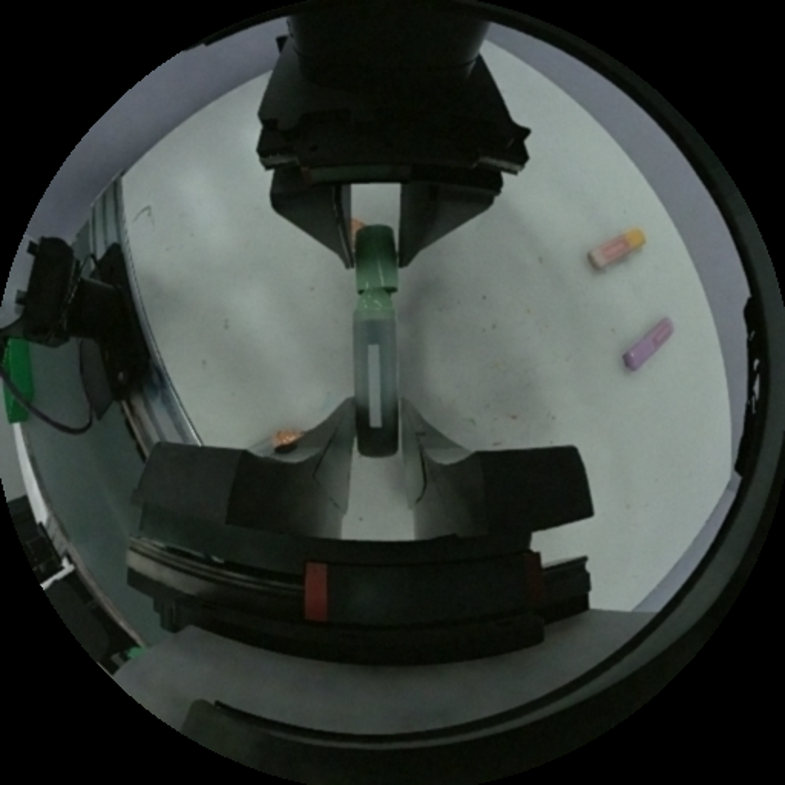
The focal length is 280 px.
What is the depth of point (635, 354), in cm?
20.4
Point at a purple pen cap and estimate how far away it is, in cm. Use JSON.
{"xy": [632, 361], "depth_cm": 20.5}
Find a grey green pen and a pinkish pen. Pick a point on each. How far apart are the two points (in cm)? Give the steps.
Grey green pen: at (371, 327), depth: about 13.9 cm
Pinkish pen: at (623, 247), depth: about 19.9 cm
Gap in the image plane: about 29.3 cm
Depth gap = 19.9 - 13.9 = 6.0 cm
Total distance = sqrt(gap in the image plane^2 + depth gap^2) = sqrt(29.3^2 + 6.0^2) = 29.9 cm
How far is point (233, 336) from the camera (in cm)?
20.9
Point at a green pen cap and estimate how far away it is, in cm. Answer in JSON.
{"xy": [368, 258], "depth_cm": 13.6}
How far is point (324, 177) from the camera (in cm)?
6.2
